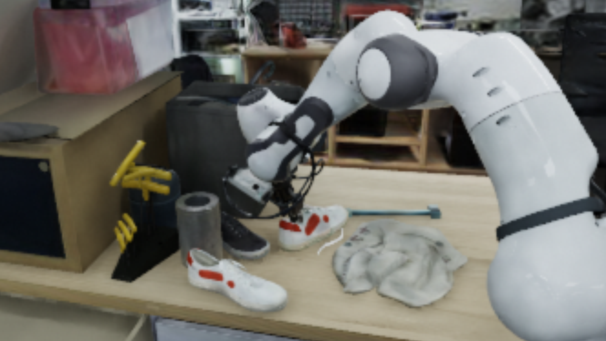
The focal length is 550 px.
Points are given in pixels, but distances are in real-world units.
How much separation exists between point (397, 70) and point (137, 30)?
1064 millimetres

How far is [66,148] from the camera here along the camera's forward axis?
1.13 m

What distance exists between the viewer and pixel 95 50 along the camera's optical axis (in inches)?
56.09

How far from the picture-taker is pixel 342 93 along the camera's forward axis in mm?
913

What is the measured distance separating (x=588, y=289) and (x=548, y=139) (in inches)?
6.31

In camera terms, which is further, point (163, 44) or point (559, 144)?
point (163, 44)

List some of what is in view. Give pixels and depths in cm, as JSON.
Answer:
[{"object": "pink white storage bin", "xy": [104, 42], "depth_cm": 141.5}, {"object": "light grey cloth", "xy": [376, 252], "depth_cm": 130.6}, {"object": "white shoe", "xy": [291, 234], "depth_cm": 133.0}]

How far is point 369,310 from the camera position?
114.8 centimetres

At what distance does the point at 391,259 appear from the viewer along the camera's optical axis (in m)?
1.26

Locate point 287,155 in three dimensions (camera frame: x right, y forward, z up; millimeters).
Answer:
(-31, 1017, 28)

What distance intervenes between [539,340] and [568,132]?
0.729 feet

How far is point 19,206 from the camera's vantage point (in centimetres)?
119.4

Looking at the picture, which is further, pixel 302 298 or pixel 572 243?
pixel 302 298

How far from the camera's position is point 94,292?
1.17 metres

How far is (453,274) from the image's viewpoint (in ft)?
4.19

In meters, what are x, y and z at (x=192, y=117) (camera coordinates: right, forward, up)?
(-0.294, 1.427, 0.141)

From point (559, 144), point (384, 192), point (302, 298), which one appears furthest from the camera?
point (384, 192)

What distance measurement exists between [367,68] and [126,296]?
749mm
